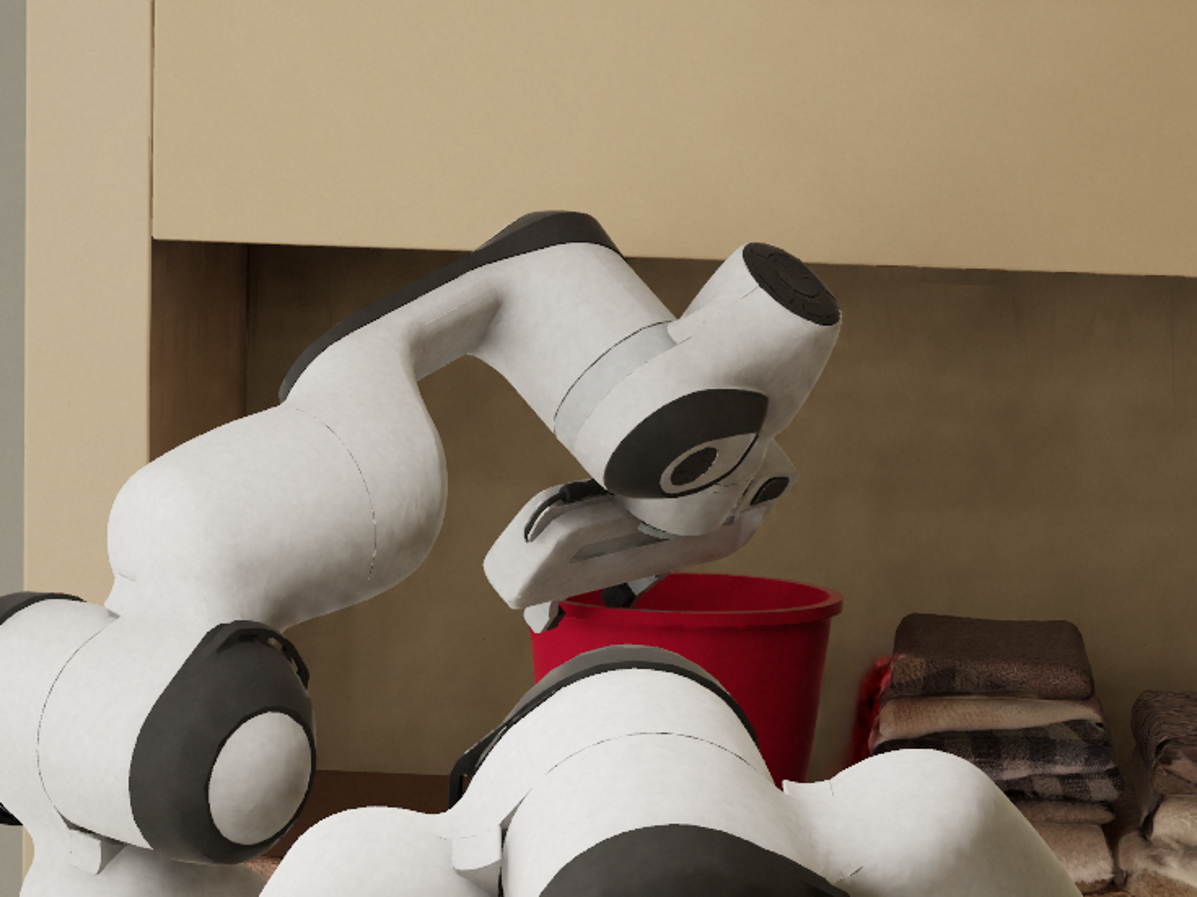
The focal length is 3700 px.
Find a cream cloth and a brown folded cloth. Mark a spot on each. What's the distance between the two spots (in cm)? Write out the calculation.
Cream cloth: at (1065, 723), depth ~ 232.5 cm
Brown folded cloth: at (1023, 665), depth ~ 234.1 cm
Offset in the image plane ~ 4.5 cm
Depth offset = 234.1 - 232.5 = 1.6 cm
Straight-line distance = sqrt(offset in the image plane**2 + depth offset**2) = sqrt(4.5**2 + 1.6**2) = 4.8 cm
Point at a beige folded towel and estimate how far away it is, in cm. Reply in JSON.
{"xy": [1191, 875], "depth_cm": 230.9}
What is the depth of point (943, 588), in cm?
263.9
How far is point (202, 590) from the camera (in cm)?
183.1
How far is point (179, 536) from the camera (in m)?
1.827
